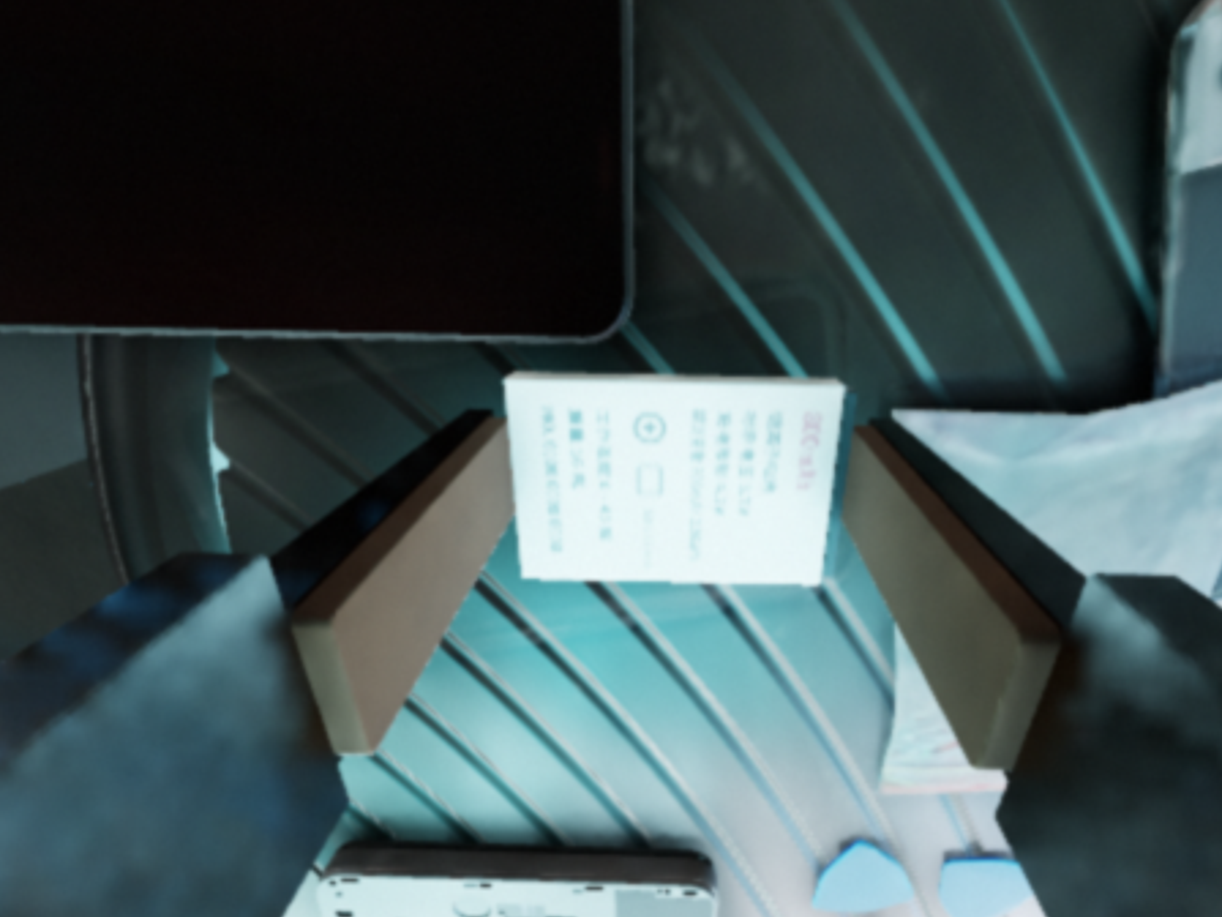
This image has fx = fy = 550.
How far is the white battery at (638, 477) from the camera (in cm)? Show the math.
Actual span: about 5.1 cm
Endpoints: (512, 475), (845, 482)
Apparent span = sqrt((845 - 512)^2 + (482 - 475)^2) = 333 px
Distance = focal length * actual span / apparent span = 550 * 5.1 / 333 = 8.4 cm
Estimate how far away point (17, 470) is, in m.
0.122
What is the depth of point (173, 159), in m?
0.093
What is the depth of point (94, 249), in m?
0.098
